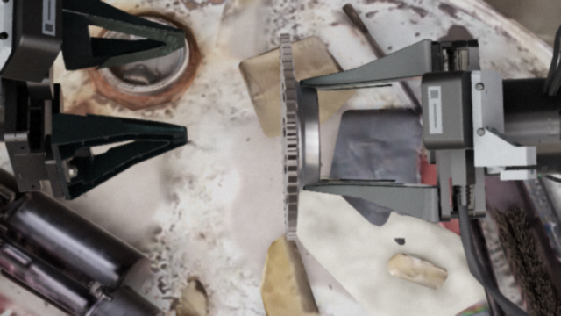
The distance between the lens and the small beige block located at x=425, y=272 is 111.6 cm.
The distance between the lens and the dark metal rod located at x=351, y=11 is 122.8 cm.
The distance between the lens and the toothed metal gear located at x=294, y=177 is 91.9 cm.
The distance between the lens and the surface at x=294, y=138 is 91.1 cm.
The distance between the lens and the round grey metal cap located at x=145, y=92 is 119.4 cm.
